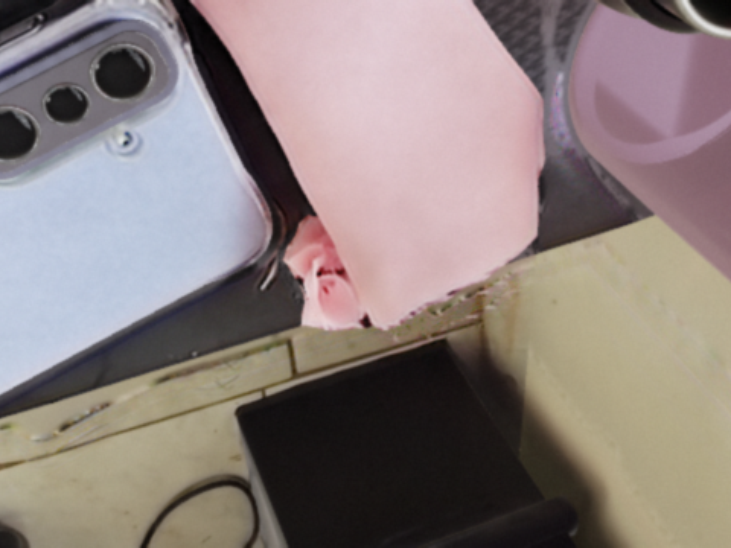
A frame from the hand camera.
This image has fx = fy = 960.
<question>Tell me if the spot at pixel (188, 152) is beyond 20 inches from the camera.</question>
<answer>No.</answer>
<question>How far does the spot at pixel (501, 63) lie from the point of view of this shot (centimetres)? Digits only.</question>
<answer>21.8</answer>
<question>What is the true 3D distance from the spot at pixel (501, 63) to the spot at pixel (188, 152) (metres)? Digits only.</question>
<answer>0.080</answer>
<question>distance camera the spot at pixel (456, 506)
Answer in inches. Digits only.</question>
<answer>48.0</answer>
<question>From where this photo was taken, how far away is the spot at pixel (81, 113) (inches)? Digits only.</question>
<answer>8.7</answer>
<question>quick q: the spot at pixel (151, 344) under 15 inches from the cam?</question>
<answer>Yes.</answer>
